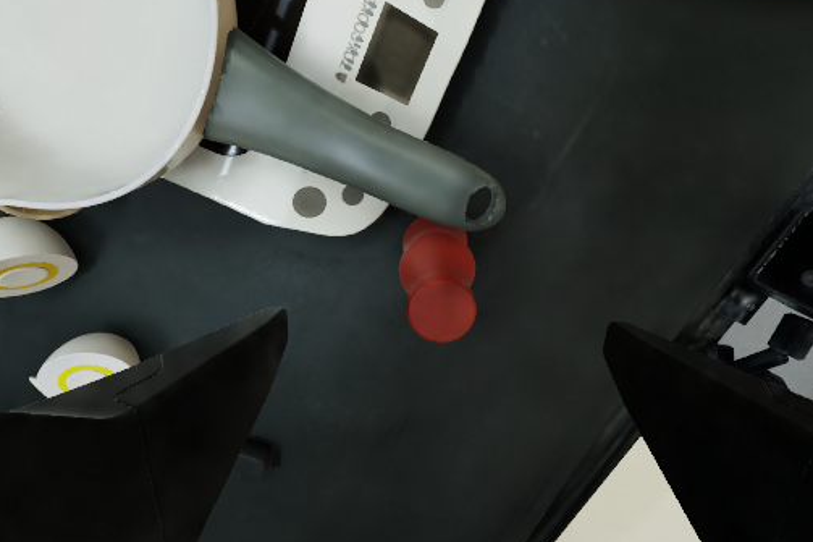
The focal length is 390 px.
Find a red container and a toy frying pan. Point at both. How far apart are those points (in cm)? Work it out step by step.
Red container: pixel (442, 267), depth: about 12.8 cm
Toy frying pan: pixel (63, 67), depth: about 13.7 cm
Difference in the image plane: about 14.8 cm
Depth difference = 13.7 - 12.8 = 0.9 cm
Total distance = sqrt(difference in the image plane^2 + depth difference^2) = sqrt(14.8^2 + 0.9^2) = 14.8 cm
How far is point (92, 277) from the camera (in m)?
0.20
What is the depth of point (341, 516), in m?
0.24
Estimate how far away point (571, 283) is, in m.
0.19
